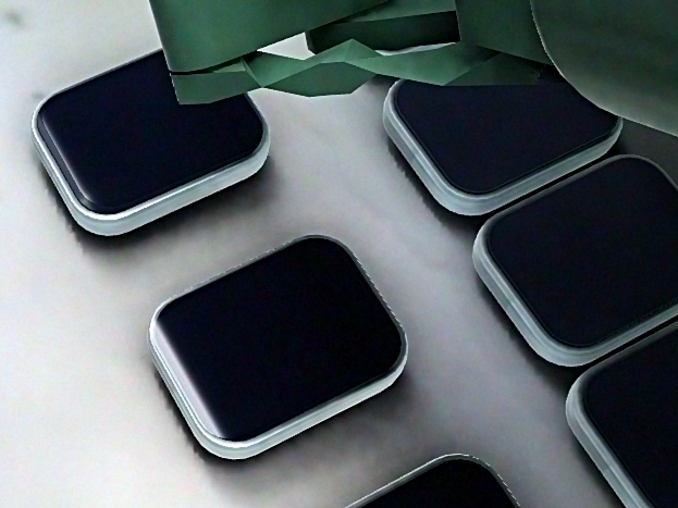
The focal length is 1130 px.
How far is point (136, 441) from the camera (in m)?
0.233
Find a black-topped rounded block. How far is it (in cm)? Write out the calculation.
Location: (575, 245)
Edges: (559, 182), (642, 333)
Apparent span = √((642 - 559)² + (333 - 182)²) = 172 px
Physical span ≈ 3.7 cm
Distance from the camera = focal length × physical span / apparent span = 1130 × 3.7 / 172 = 24.3 cm
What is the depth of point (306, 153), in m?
0.262
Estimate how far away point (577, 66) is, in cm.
10.2
